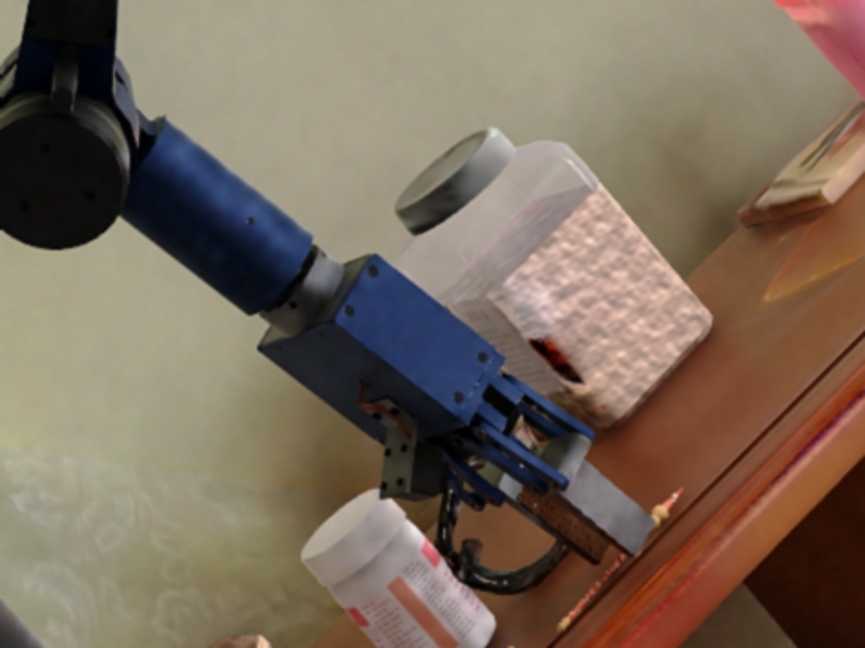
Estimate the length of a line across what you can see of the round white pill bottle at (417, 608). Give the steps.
Real span ≈ 5.1 cm
Endpoints: (376, 645), (454, 577)
Span in pixels = √((454 − 376)² + (645 − 577)²) = 103 px
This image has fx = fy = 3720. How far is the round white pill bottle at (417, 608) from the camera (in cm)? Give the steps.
Depth = focal length × real span / span in pixels = 3720 × 5.1 / 103 = 184.2 cm
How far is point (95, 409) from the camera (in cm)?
203.7
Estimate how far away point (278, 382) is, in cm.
208.0
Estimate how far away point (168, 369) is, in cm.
205.4
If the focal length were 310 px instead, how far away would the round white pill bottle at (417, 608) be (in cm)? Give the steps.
Depth = focal length × real span / span in pixels = 310 × 5.1 / 103 = 15.3 cm
